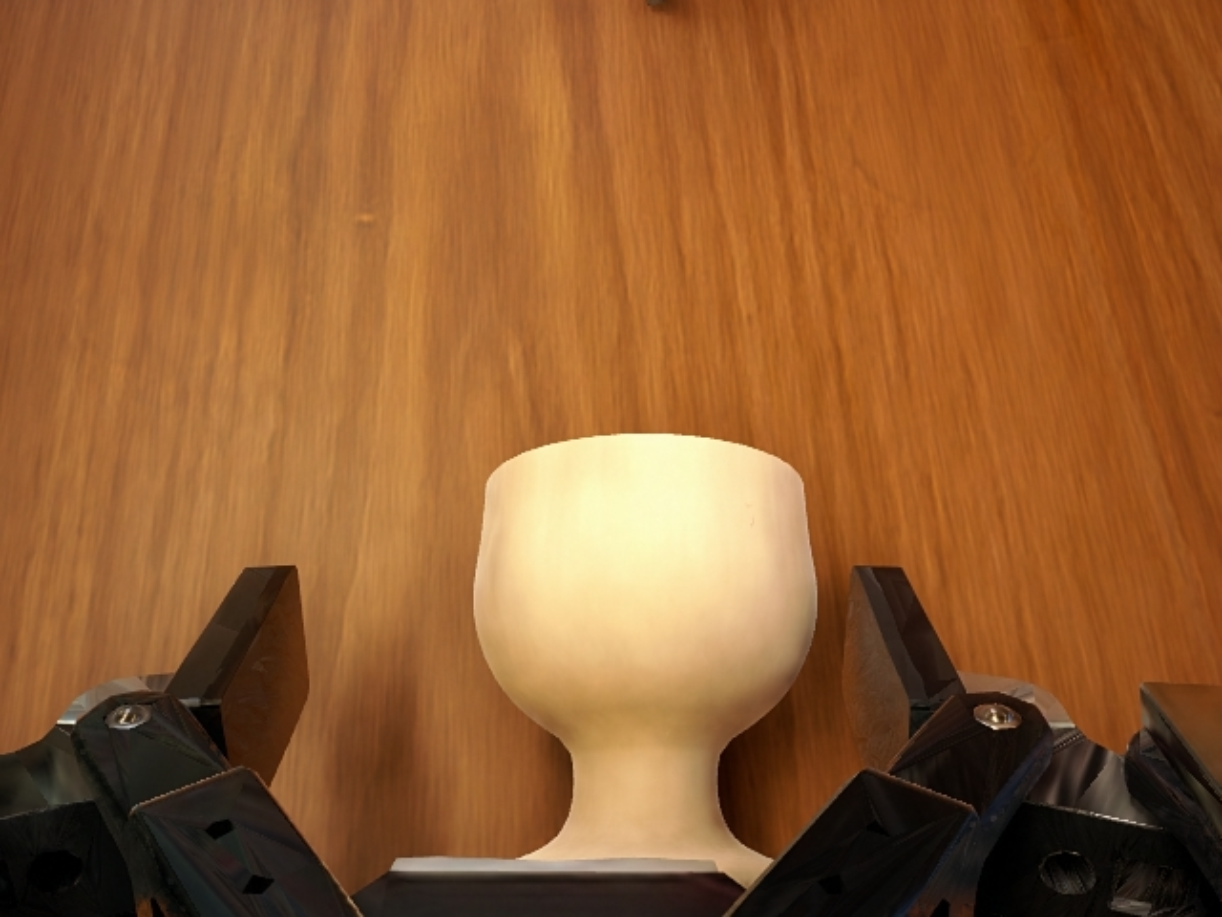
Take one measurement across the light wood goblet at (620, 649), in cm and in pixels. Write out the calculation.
Physical size ≈ 4.3 cm
Endpoints: (477, 632), (799, 671)
Apparent size = √((799 - 477)² + (671 - 632)²) = 324 px
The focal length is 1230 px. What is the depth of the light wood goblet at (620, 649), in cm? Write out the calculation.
Depth = focal length × physical size / apparent size = 1230 × 4.3 / 324 = 16.3 cm
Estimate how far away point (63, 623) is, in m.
0.202
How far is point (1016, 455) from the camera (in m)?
0.210
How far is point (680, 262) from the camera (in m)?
0.229
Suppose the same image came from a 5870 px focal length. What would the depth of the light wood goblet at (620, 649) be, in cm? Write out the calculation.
Depth = focal length × physical size / apparent size = 5870 × 4.3 / 324 = 77.9 cm
